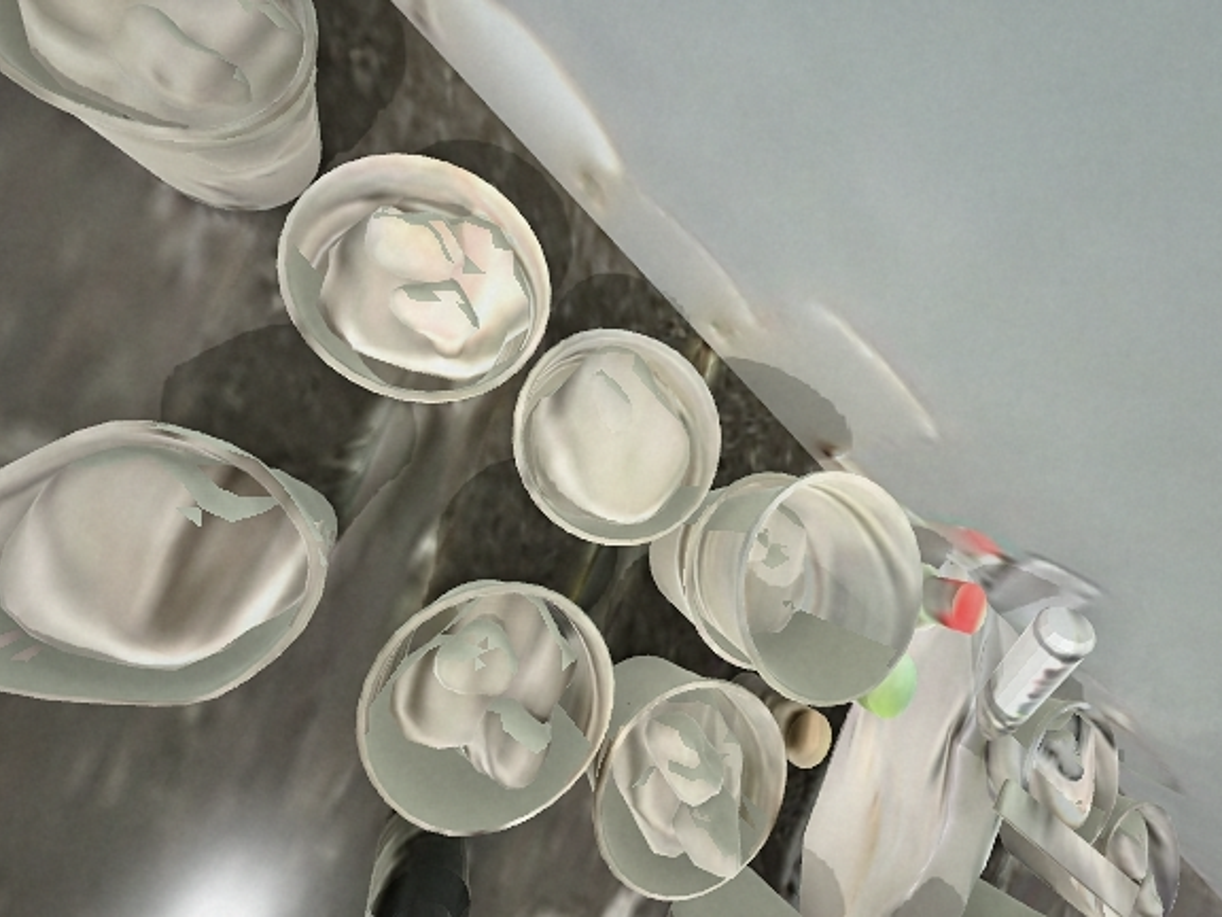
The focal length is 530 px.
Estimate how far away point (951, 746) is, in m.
0.217
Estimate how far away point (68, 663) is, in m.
0.109
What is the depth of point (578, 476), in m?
0.145
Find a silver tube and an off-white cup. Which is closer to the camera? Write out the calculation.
Silver tube: pixel (1055, 642), depth ≈ 17.3 cm
Off-white cup: pixel (633, 402), depth ≈ 14.9 cm
Depths: 14.9 < 17.3
Closer: off-white cup
